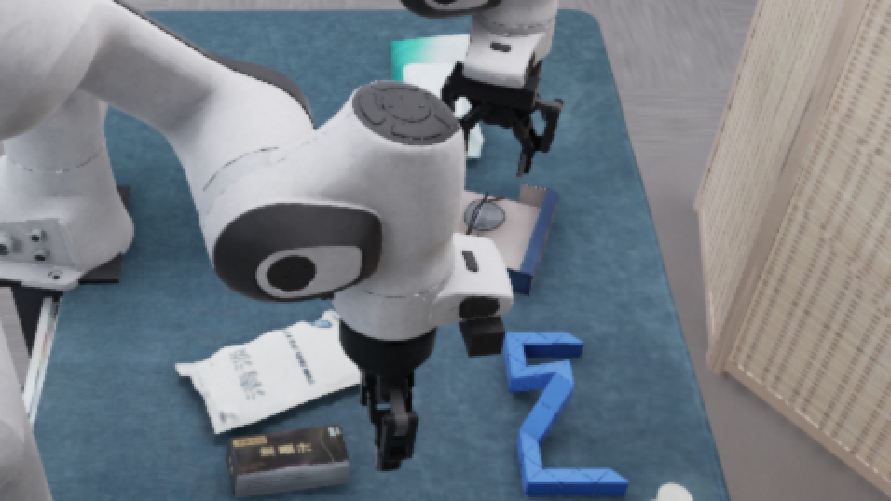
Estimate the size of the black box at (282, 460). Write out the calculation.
Real size ≈ 11.9 cm
Opposite edges: (227, 468), (346, 452)
Size in the image = sqrt((346 - 227)^2 + (468 - 452)^2) = 120 px
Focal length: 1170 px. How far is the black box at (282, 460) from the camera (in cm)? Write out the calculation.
Distance from the camera = focal length * real size / size in the image = 1170 * 11.9 / 120 = 116.0 cm
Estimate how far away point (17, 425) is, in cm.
77.5
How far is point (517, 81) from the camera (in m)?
1.20
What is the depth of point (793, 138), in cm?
188.0
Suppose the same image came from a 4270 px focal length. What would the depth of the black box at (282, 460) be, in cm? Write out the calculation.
Distance from the camera = focal length * real size / size in the image = 4270 * 11.9 / 120 = 423.4 cm
